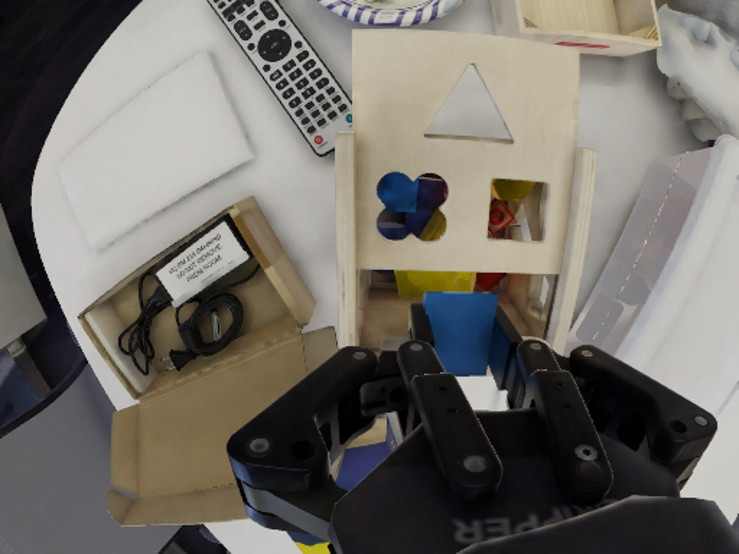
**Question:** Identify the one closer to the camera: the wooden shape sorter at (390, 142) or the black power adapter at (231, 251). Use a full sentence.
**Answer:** In this photo, of the wooden shape sorter at (390, 142) and the black power adapter at (231, 251), the one closer to the camera is the wooden shape sorter.

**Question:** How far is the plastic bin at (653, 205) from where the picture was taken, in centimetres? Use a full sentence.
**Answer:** Relative to the camera, the plastic bin at (653, 205) sits at a depth of 27.2 centimetres.

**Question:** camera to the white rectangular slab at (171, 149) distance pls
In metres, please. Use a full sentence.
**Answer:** Looking through the camera, the white rectangular slab at (171, 149) is about 0.316 metres away.

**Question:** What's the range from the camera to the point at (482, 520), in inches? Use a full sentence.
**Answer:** The point at (482, 520) is at a depth of 2.4 inches.

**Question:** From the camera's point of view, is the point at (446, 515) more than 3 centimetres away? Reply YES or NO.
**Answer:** YES

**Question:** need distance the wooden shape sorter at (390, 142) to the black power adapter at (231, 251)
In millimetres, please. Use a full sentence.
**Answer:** The Euclidean distance from the wooden shape sorter at (390, 142) to the black power adapter at (231, 251) measures 193 millimetres.

